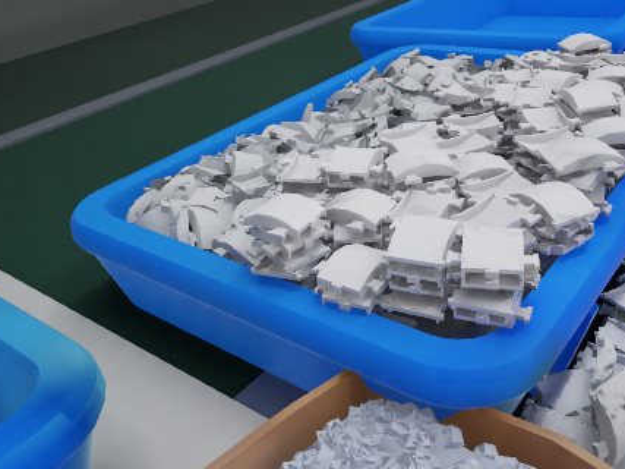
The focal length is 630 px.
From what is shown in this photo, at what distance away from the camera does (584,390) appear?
0.842 ft

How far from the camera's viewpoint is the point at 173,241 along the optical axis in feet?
1.038

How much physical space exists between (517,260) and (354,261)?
0.208ft

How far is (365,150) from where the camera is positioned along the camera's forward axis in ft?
1.008

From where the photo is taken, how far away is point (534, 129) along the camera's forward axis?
1.087 ft

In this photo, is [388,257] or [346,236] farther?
[346,236]

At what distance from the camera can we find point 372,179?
0.300 m

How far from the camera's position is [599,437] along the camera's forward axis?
0.238 metres

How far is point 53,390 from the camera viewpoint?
0.222 m

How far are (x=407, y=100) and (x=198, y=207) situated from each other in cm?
20.2

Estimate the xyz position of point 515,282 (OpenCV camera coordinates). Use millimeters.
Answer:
(72, 17, 224)

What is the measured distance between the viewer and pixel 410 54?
55.2 cm

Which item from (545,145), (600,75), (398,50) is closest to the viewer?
(545,145)

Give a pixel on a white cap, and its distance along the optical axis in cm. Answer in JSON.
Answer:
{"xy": [533, 126], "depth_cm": 33.2}

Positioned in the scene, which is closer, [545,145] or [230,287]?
[230,287]

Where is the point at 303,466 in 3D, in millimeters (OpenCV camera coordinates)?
(-3, 82, 224)

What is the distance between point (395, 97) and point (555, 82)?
112mm

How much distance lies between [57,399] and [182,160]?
0.217 m
